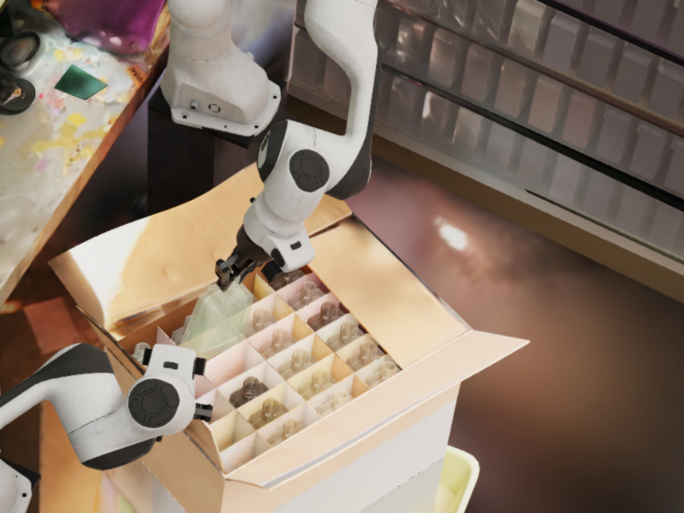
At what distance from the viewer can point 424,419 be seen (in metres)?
4.114

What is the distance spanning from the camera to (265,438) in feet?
12.689

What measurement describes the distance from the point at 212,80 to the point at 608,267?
1183mm

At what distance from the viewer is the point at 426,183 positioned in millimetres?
4982

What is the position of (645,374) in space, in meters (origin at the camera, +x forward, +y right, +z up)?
(4.792, 0.636, -0.248)

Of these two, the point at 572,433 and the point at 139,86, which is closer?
the point at 139,86

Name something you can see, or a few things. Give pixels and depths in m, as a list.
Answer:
- green slab (78,80): 4.246 m

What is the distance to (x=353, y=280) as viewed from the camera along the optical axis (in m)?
4.046

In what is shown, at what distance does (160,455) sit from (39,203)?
52.5cm

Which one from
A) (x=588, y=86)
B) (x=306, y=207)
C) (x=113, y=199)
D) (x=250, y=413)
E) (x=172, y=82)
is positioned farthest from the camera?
(x=113, y=199)

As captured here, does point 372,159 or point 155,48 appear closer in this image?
point 155,48

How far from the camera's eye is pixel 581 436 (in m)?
4.685

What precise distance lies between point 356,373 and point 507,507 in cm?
76.5

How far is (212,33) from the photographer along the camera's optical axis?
405.7 centimetres

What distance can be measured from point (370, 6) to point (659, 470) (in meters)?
1.439

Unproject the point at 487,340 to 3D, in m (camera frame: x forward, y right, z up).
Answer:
(3.935, 0.252, -0.144)

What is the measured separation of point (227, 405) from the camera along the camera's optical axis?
152.38 inches

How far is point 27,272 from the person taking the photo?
4703 mm
